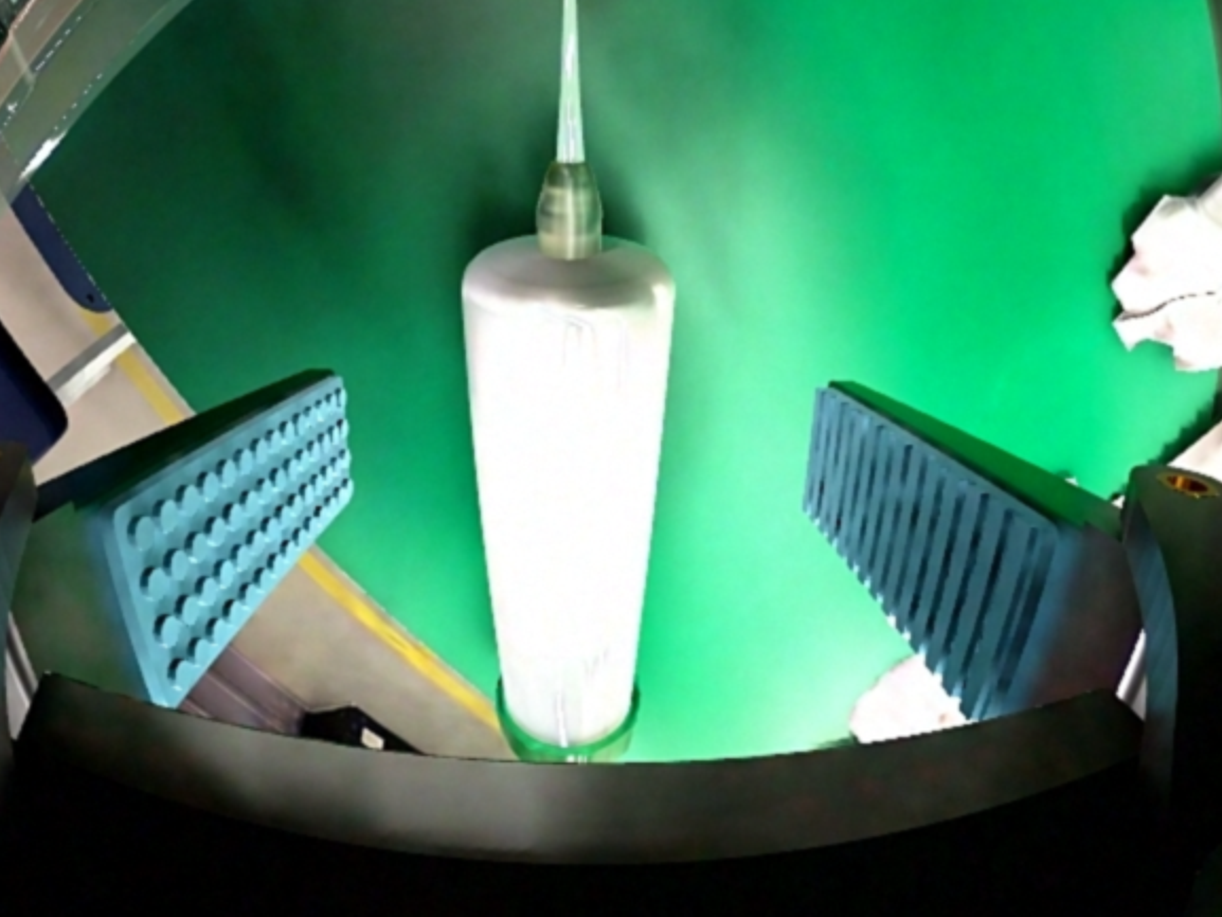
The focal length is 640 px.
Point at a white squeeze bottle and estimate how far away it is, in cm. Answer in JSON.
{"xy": [558, 632], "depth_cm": 15.4}
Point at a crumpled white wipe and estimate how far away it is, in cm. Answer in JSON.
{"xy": [1216, 265], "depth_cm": 12.2}
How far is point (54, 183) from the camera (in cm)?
13.0
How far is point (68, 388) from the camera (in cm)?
60.5
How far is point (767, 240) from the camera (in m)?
0.149
